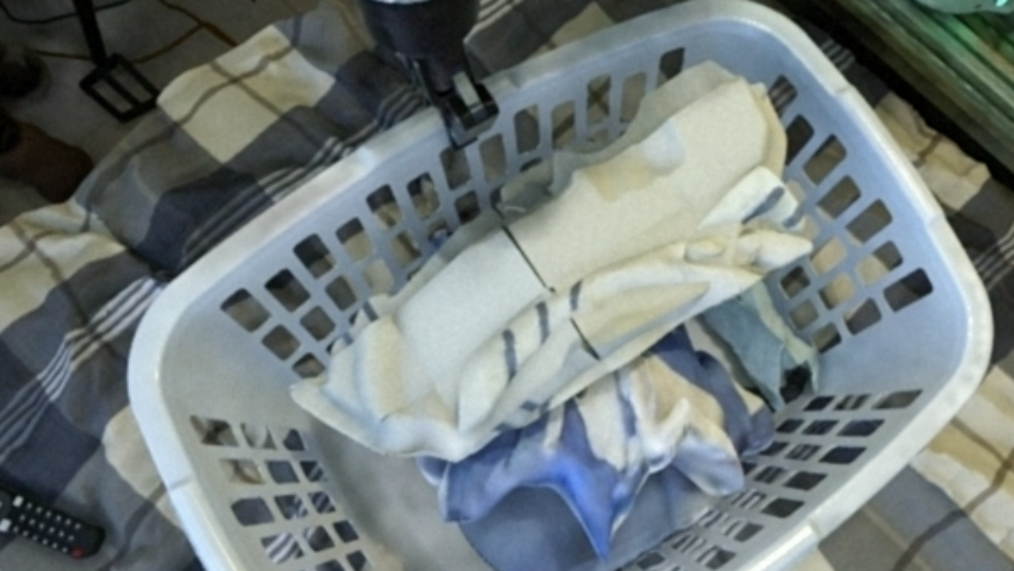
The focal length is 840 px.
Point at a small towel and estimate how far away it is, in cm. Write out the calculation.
Position in the image: (779, 344)
Endpoints: (741, 364), (788, 328)
Apparent span = √((788 − 741)² + (364 − 328)²) = 59 px
True span ≈ 5.9 cm
Distance from the camera = focal length × true span / apparent span = 840 × 5.9 / 59 = 84.0 cm
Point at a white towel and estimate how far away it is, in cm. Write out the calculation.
Position in the image: (593, 260)
Endpoints: (328, 423), (785, 137)
Apparent span = √((785 − 328)² + (423 − 137)²) = 539 px
True span ≈ 40.6 cm
Distance from the camera = focal length × true span / apparent span = 840 × 40.6 / 539 = 63.3 cm
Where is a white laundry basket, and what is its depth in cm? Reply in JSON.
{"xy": [242, 376], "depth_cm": 68.0}
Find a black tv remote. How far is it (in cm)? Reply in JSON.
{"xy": [63, 536], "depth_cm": 78.0}
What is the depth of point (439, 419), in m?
0.596
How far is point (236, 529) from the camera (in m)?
0.573
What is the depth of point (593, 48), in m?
0.647
